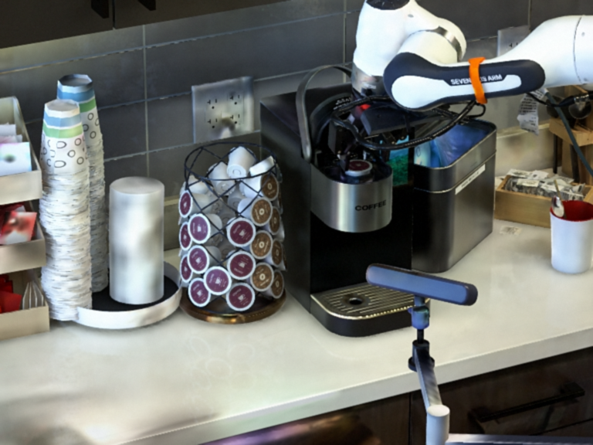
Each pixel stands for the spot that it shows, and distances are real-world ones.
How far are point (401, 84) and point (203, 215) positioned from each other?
53.0cm

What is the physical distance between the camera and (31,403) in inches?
154.47

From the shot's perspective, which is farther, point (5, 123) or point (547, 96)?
point (547, 96)

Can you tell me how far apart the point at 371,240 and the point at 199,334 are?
1.148ft

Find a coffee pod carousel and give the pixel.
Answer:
[195,198]

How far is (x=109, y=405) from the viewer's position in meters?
3.92

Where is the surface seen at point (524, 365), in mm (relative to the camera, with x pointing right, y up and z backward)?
(402, -252, -4149)

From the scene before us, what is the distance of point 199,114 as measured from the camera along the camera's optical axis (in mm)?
4357

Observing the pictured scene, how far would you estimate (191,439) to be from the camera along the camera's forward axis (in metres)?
3.87

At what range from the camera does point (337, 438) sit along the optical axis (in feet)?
13.18

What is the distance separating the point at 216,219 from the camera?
4.12 metres

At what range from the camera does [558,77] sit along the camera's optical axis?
3709 millimetres

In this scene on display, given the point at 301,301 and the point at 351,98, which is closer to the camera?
the point at 351,98

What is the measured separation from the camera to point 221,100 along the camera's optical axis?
4365 mm

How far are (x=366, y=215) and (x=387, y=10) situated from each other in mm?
406

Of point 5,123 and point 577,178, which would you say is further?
point 577,178

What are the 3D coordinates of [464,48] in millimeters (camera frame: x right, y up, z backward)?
(273, 284, -3839)

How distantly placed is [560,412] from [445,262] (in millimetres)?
352
